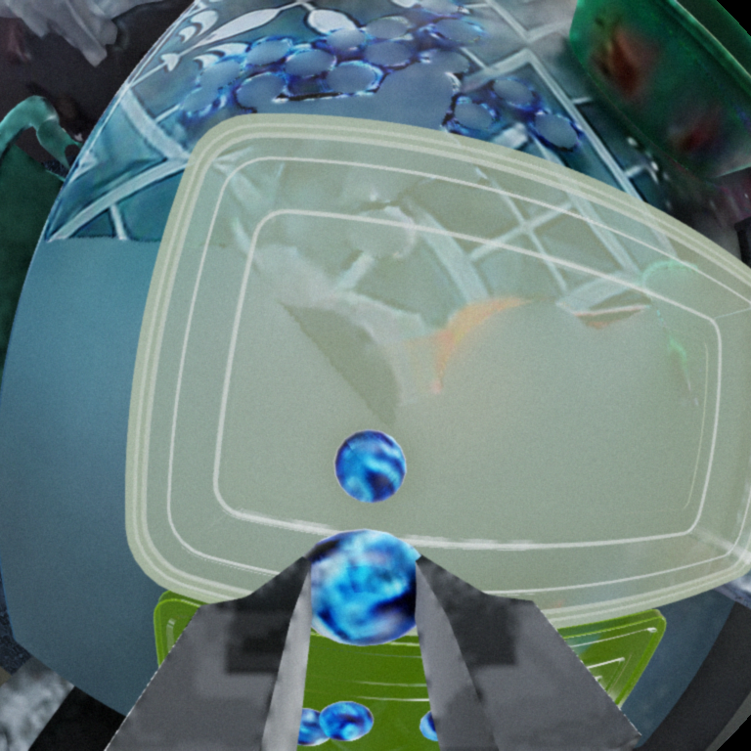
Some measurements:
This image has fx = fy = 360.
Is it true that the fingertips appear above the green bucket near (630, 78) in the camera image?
No.
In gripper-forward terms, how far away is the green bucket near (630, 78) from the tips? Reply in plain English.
Depth-wise, along the approach, the green bucket near (630, 78) lies in front of the fingers by 4.4 centimetres.
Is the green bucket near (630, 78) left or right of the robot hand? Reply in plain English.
To center on the green bucket near (630, 78), the arm must translate right.
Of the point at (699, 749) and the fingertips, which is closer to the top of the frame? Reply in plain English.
The fingertips are closer to the top edge than the point at (699, 749).
